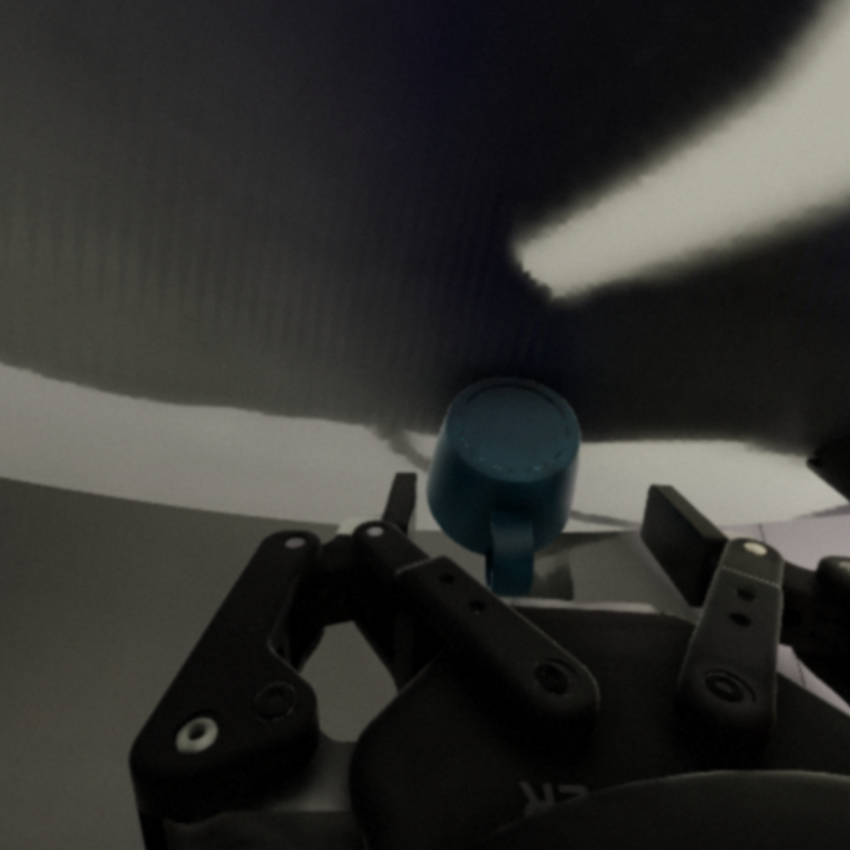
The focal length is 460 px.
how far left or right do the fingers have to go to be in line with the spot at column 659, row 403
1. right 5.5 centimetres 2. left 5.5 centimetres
1
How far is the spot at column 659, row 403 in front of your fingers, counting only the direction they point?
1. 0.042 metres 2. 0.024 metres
2
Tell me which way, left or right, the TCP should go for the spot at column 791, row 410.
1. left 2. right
2
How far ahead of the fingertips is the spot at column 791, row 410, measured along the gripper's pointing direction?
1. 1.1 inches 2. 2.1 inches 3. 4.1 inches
1
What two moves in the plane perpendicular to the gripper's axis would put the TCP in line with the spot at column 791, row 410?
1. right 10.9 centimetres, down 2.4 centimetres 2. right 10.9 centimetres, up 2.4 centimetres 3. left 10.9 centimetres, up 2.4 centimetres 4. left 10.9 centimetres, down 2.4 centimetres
2
